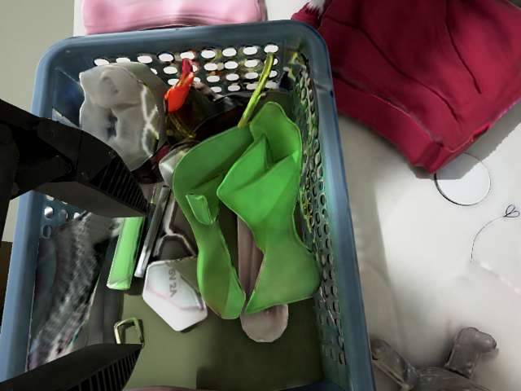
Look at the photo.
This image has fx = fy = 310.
Query: If I wanted my jaws lined up with the white plug charger near (174, 287), how far would I slide sideways, in mm? Leave out the unit. Count left as positive.
Result: -3
Query: What would it take, sideways and vertically, for the arm to point at the white round disc near (461, 182), in mm? Leave out the unit. Positive means left and down.
Result: (-247, -84)
Query: Compute the displacement from the fingertips to the bright green cloth near (260, 163) in the end-effector frame. Measure in mm. Leave out the unit. Use signs: + is left and down and forward.
Result: (-74, -74, +17)
Query: Between point (506, 0) and point (253, 134), which sits closer to the tool tip?
Result: point (253, 134)
